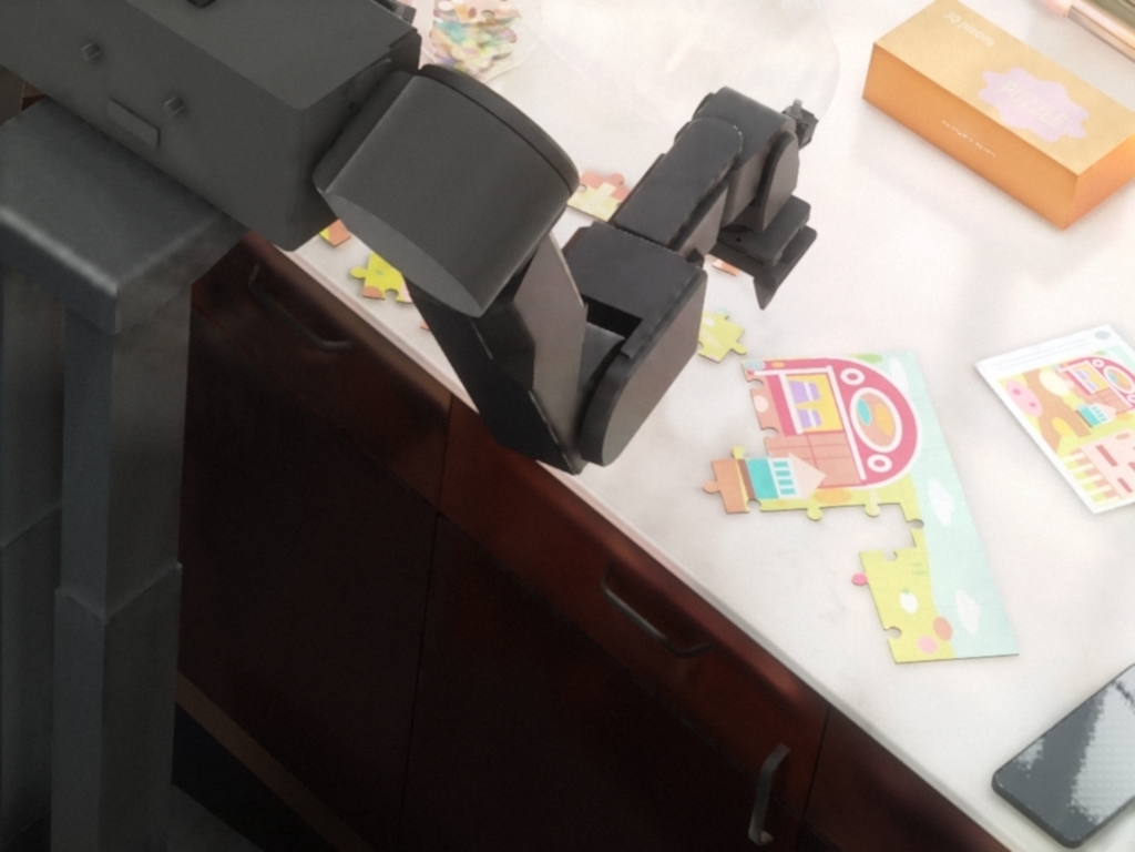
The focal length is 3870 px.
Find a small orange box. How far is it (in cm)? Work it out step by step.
Position in the image: (1038, 111)
Endpoints: (886, 32), (1122, 187)
Size in pixels = √((1122 - 886)² + (187 - 32)²) = 282 px
Real size ≈ 23.6 cm
Distance = focal length · real size / size in pixels = 3870 · 23.6 / 282 = 323.9 cm
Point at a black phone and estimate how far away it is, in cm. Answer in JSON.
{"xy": [1093, 758], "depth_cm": 280.2}
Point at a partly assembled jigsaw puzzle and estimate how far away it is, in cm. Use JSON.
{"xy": [842, 416], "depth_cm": 302.9}
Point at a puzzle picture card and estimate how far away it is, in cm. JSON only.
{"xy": [1095, 396], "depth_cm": 307.6}
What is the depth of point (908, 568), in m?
2.924
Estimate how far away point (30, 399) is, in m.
2.527
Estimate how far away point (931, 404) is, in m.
3.049
